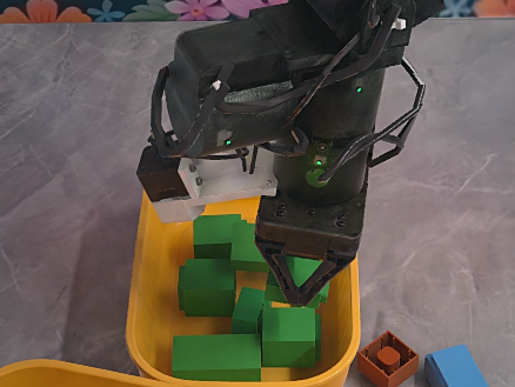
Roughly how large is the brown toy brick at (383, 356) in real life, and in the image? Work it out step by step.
Actual size ≈ 3.7 cm
Edge pixels: (369, 343), (406, 379)
Size in the image = √((406 - 369)² + (379 - 343)²) = 52 px
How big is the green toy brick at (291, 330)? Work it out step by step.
Actual size ≈ 4.5 cm
Edge pixels: (291, 307), (291, 368)
Size in the image = 368 - 307 = 61 px
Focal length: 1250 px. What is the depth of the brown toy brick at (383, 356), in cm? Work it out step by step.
Distance = focal length × actual size / size in the image = 1250 × 3.7 / 52 = 88.9 cm
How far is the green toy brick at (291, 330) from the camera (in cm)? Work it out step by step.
Distance = focal length × actual size / size in the image = 1250 × 4.5 / 61 = 92.2 cm
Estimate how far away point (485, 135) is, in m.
1.118
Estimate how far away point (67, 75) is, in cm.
118.5
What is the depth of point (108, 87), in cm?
117.2
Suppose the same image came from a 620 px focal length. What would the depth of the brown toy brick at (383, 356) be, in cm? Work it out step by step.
Distance = focal length × actual size / size in the image = 620 × 3.7 / 52 = 44.1 cm
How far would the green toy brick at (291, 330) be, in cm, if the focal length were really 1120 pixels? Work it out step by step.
Distance = focal length × actual size / size in the image = 1120 × 4.5 / 61 = 82.6 cm
